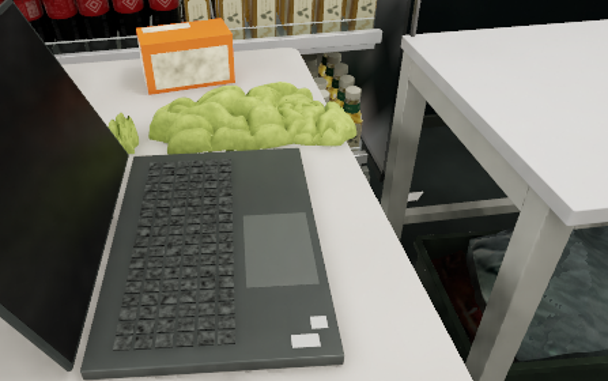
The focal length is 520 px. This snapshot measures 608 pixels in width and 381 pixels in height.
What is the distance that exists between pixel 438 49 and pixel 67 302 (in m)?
0.862

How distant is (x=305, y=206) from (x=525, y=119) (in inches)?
16.45

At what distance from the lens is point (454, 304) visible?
3.996 ft

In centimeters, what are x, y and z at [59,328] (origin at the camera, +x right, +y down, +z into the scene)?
(-21.2, 12.0, 43.1)

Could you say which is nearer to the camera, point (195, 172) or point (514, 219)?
point (195, 172)

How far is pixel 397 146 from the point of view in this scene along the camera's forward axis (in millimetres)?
1230

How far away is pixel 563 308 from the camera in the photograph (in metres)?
1.103

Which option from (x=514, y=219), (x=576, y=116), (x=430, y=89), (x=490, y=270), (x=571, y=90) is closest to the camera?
(x=576, y=116)

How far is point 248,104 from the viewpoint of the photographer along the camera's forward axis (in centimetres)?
76.8

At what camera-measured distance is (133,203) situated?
623 mm

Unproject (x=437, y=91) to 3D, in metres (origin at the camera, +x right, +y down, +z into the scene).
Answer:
(0.243, -0.181, 1.004)

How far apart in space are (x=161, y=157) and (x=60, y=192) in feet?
0.679

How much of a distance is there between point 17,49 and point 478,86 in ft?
2.357

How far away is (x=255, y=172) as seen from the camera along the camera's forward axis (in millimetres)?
684

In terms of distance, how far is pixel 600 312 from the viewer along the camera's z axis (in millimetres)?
1100

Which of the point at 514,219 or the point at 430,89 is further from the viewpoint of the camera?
the point at 514,219

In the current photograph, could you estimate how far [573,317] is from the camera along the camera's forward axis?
3.584 ft
